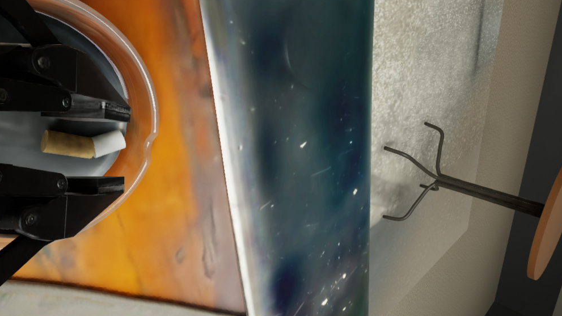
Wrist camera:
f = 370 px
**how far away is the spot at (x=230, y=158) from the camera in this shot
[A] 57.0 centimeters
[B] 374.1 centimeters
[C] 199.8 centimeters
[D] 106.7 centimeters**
[A]

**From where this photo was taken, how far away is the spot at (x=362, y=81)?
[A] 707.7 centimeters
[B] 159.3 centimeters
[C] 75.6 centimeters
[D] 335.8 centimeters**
[C]

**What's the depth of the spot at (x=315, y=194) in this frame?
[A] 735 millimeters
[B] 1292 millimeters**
[A]

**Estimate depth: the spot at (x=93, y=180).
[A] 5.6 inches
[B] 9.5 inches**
[A]

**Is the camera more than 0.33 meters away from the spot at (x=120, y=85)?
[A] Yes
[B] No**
[B]

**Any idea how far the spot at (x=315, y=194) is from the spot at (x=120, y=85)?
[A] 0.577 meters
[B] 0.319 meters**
[A]

